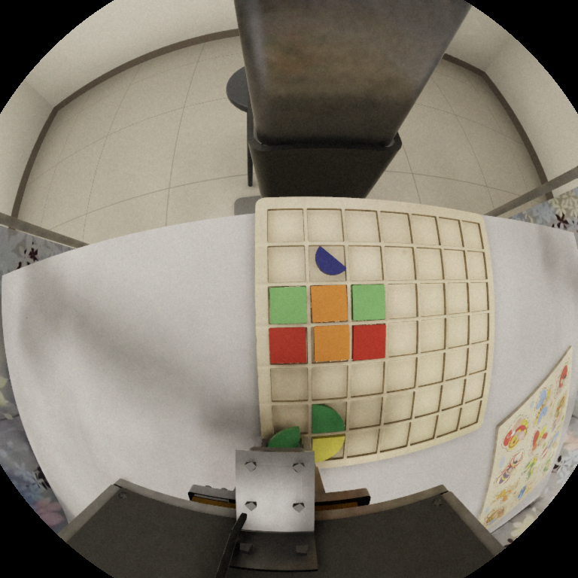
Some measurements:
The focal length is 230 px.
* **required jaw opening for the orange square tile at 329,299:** 2.6 centimetres
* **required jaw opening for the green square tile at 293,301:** 2.6 centimetres
